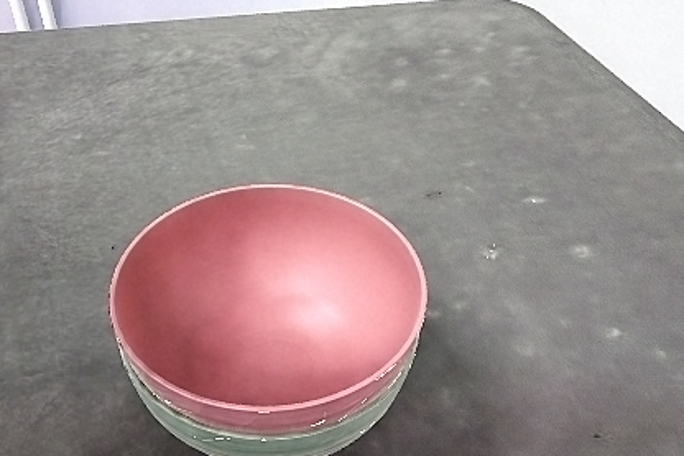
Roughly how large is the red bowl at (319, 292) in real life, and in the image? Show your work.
True size ≈ 14.6 cm
Edges: (108, 309), (425, 309)
Size in the image = 425 - 108 = 317 px
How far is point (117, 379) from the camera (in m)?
0.38
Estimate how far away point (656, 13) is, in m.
0.63
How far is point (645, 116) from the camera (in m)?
0.64
